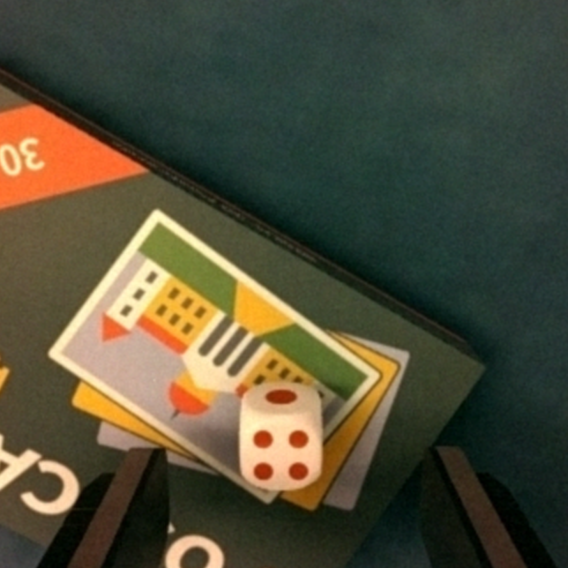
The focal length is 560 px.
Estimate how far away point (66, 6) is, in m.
0.128
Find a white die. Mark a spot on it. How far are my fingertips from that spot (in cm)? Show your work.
Where the fingertips would meet: pixel (294, 494), depth ≈ 11.6 cm
White die: pixel (283, 436), depth ≈ 11.1 cm
Forward = object depth − fingertip depth = 11.1 − 11.6 = -0.5 cm
Right of the fingertips ≈ -0.2 cm
Down from the fingertips ≈ -1.4 cm
Distance = √(forward² + right² + down²) = √((-0.5)² + (-0.2)² + (-1.4)²) = 1.5 cm
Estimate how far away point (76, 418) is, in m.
0.130
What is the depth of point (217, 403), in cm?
12.9
